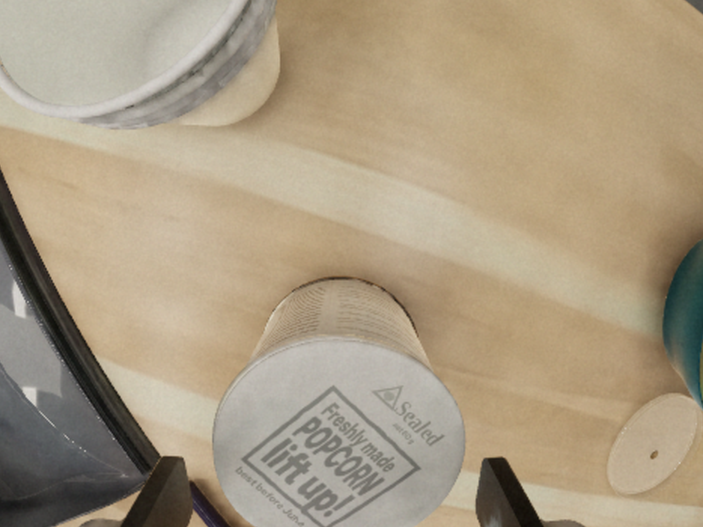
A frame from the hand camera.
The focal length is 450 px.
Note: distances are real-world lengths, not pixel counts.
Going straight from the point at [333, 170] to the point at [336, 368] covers 104 millimetres.
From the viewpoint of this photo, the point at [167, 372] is 211 millimetres away.
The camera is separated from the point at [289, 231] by 201 millimetres.
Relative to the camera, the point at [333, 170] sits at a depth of 197 millimetres.
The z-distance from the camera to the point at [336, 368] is 120 millimetres.
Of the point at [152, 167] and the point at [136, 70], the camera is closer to the point at [136, 70].
